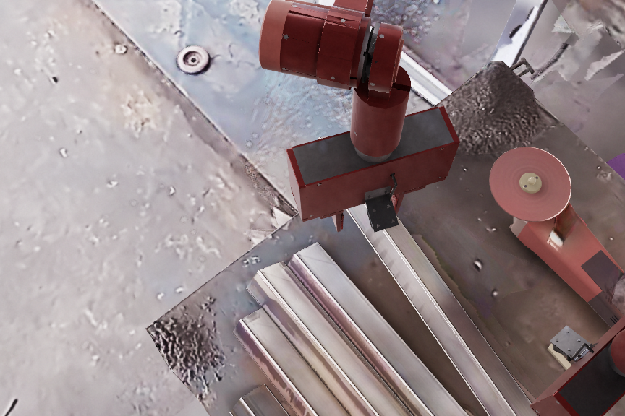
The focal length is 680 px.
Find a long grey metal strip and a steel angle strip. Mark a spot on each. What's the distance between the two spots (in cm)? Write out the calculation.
Long grey metal strip: pixel (449, 318), depth: about 86.3 cm
Steel angle strip: pixel (337, 370), depth: about 82.7 cm
Gap across the image: about 15.3 cm
Depth gap = 86.3 - 82.7 = 3.6 cm
Straight-line distance = sqrt(gap across the image^2 + depth gap^2) = sqrt(15.3^2 + 3.6^2) = 15.7 cm
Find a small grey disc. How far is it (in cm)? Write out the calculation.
Position in the image: (202, 61)
Opposite edges: (176, 60), (210, 60)
Span in pixels = 210 - 176 = 34 px
True span: about 9.6 cm
Distance from the camera = focal length * true span / span in pixels = 680 * 9.6 / 34 = 192.0 cm
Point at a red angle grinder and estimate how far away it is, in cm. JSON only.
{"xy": [550, 222], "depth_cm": 88.0}
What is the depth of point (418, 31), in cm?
200.2
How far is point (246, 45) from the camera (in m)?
1.965
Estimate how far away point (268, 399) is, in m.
0.834
